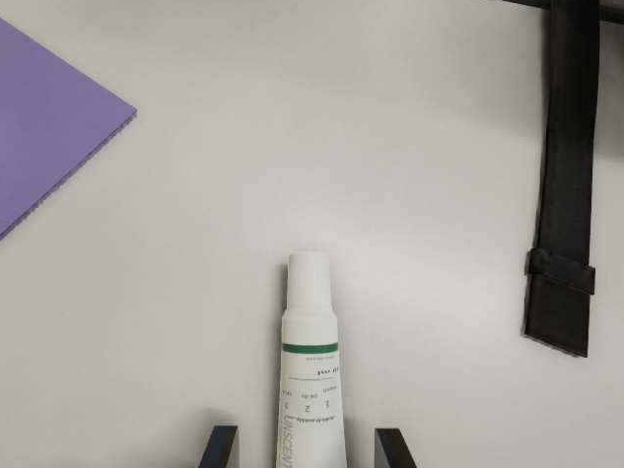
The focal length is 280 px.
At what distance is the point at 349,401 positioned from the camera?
121mm

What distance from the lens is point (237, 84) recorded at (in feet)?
0.534

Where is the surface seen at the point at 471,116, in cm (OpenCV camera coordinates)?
(9.2, -6.9, 16.4)

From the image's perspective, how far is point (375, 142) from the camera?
156 millimetres

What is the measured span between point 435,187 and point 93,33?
0.238m

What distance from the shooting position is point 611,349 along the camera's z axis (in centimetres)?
13.3

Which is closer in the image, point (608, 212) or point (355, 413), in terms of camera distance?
point (355, 413)

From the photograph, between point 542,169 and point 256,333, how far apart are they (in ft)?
0.563

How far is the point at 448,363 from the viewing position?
127 millimetres

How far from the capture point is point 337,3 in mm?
185

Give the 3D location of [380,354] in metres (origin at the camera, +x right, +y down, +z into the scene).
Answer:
(0.029, 0.052, 0.127)

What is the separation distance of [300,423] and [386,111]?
15.8 centimetres

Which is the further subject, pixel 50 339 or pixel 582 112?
pixel 582 112

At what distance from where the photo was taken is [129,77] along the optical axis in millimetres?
161

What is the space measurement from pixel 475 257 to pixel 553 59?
5.36 inches

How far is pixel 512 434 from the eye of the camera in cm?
12.2
